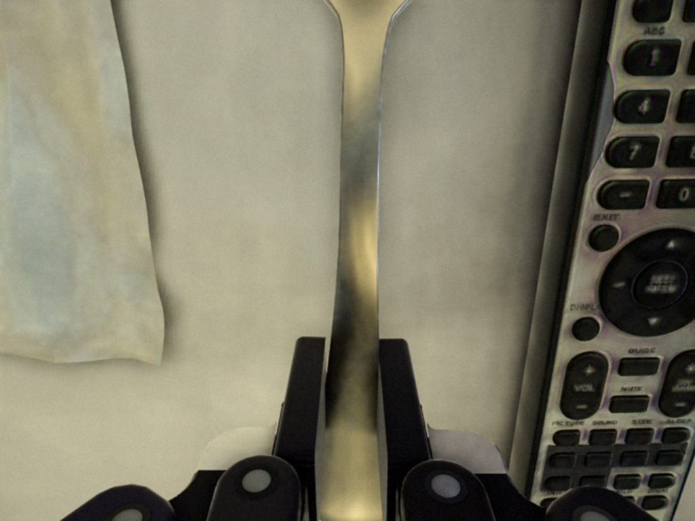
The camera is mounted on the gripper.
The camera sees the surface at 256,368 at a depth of 15.8 centimeters.
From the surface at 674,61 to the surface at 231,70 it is 10.0 centimeters.
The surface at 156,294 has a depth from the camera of 14.3 centimeters.
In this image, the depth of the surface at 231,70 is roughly 12.2 centimeters.
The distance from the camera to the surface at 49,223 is 13.0 centimeters.
